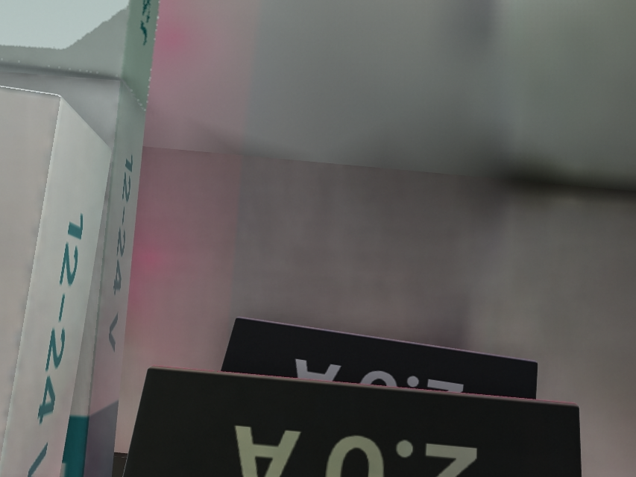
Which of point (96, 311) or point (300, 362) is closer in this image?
point (96, 311)

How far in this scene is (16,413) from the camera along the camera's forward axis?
3.90 inches

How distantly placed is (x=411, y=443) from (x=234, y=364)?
2.71 inches

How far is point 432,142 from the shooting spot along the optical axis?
0.195 meters

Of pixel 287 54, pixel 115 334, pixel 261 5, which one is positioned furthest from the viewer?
pixel 115 334

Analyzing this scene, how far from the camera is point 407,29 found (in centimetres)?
11.6

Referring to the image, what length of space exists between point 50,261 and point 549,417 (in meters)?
0.070

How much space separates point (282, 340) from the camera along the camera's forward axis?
19.1cm

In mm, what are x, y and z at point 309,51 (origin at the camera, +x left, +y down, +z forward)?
(1, -27, 131)

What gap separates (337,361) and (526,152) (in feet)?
0.198

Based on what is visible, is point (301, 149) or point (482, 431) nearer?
point (482, 431)

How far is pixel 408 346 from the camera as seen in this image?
0.189 m

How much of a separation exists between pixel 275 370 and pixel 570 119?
7.6 cm

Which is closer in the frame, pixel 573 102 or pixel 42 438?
pixel 42 438

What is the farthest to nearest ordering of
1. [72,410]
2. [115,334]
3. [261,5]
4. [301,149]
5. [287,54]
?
[301,149] > [115,334] > [72,410] > [287,54] > [261,5]

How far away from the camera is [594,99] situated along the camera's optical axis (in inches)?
5.63

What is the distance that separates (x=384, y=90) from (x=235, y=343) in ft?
0.220

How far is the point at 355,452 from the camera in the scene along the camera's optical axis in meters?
0.126

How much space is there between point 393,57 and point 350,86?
21mm

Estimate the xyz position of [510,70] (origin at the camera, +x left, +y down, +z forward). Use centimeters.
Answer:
(-2.8, -2.4, 13.1)

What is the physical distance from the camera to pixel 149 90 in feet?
0.557

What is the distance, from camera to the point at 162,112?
0.627ft

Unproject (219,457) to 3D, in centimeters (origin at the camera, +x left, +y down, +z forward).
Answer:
(1.4, 3.0, 12.6)
